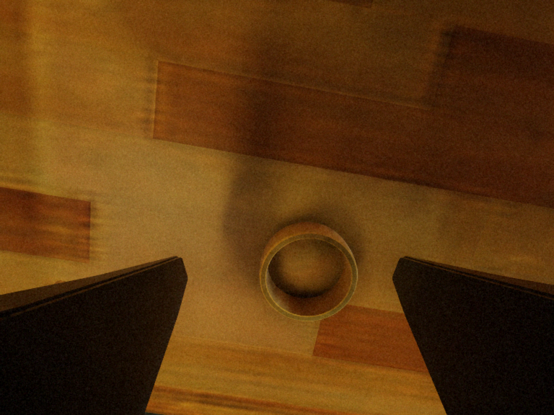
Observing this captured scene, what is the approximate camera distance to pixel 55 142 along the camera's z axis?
12.3cm

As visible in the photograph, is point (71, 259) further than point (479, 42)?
Yes

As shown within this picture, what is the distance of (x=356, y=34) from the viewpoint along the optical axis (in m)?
0.113

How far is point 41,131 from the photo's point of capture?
0.122 m

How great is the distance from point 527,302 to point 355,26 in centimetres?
10.4

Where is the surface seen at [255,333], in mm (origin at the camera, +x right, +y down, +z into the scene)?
(-10, 60, 145)

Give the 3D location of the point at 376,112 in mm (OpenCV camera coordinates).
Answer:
(39, -37, 120)

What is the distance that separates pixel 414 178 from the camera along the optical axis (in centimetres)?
12.6

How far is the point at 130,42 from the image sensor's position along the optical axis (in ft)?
0.375

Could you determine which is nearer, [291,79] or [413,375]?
[291,79]

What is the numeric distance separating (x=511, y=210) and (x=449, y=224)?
26mm

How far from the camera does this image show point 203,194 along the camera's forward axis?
0.422 feet

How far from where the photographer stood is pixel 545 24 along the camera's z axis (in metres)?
0.112

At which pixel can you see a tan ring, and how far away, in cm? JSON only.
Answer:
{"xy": [280, 298], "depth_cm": 13.2}

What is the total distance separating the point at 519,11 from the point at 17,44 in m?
0.186

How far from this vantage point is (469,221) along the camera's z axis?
13.1 cm

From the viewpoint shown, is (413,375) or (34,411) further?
(413,375)

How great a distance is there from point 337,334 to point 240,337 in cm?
4.6
